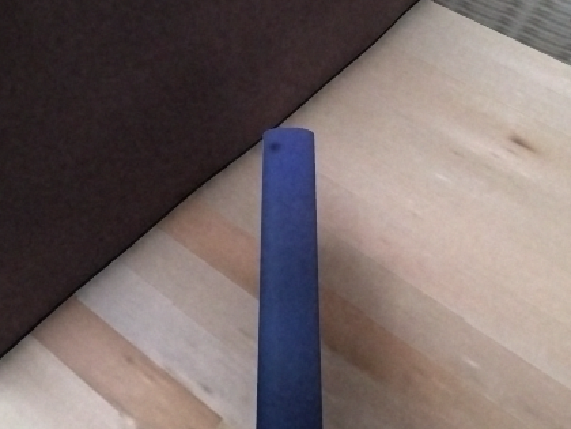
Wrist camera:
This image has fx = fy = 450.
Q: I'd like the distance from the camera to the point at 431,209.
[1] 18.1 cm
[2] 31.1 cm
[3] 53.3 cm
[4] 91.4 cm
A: 2
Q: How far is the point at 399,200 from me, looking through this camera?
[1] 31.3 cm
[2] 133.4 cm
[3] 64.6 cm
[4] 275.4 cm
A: 1
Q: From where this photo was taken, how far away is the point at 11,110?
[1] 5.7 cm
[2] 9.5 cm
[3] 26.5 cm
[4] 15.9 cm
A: 4
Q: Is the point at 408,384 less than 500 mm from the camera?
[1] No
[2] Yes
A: 2
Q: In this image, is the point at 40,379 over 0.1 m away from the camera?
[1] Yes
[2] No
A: 1
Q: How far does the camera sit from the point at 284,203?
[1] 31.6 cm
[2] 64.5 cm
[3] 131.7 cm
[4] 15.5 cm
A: 4
